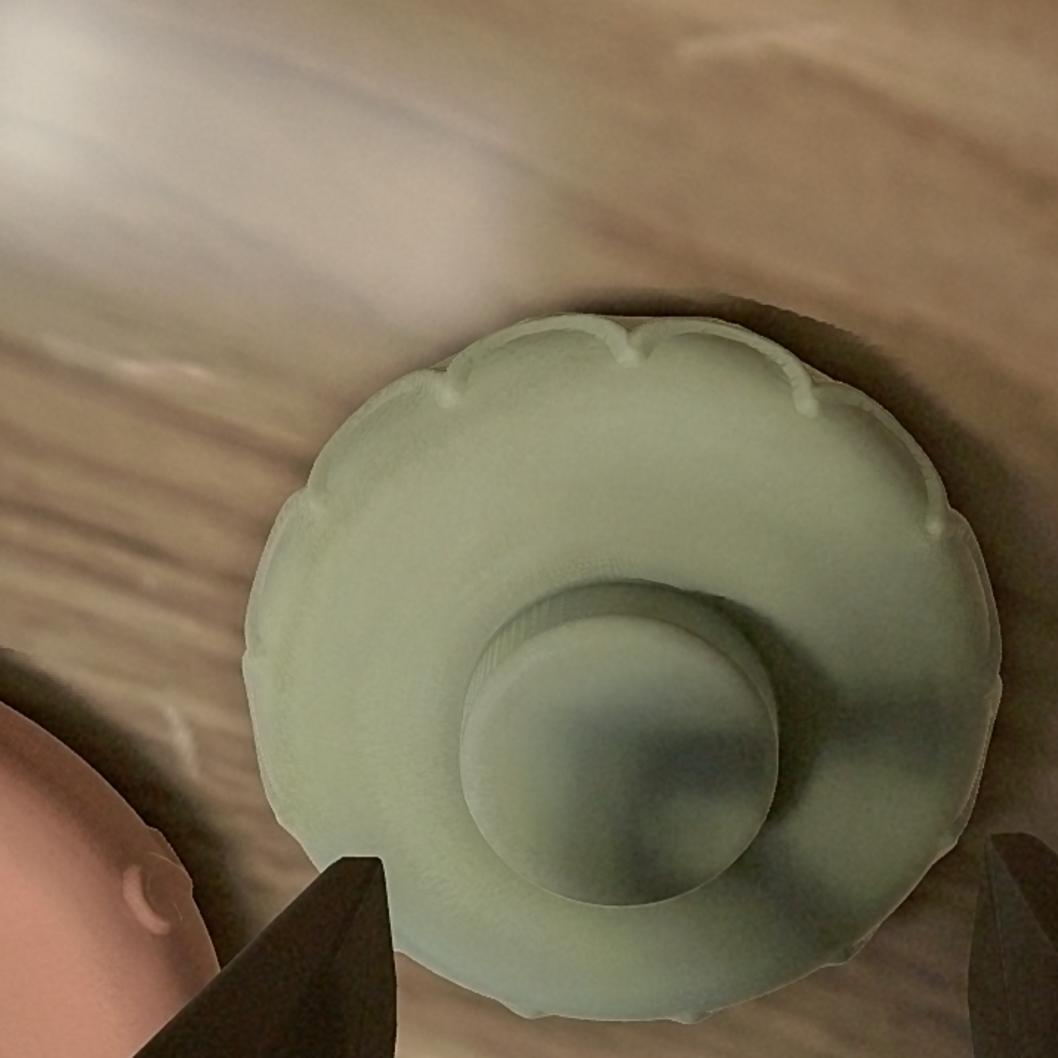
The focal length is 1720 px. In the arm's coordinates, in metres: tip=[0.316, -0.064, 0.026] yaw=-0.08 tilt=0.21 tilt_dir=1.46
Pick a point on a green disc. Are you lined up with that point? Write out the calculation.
Green disc: at (750, 669)
Where the gripper would land: (673, 765)
Gap right in the image: about 0.005 m
Gap up in the image: about 0.007 m
Image right, in the arm's axes = (cos(yaw), sin(yaw)) = (cos(-0.08), sin(-0.08)) = (0.997, -0.080)
Image up, in the arm's axes = (-sin(yaw), cos(yaw)) = (0.080, 0.997)
Move = gap right * image right + gap up * image up = 0.005 * (0.997, -0.080) + 0.007 * (0.080, 0.997) = (0.006, 0.007) m
Goal = tip + move = (0.316, -0.064) + (0.006, 0.007) = (0.322, -0.057) m
Length of the move = sqrt(0.006^2 + 0.007^2) = 0.009 m
Lined up (within 0.02 m)? 0.009 < 0.02, so yes
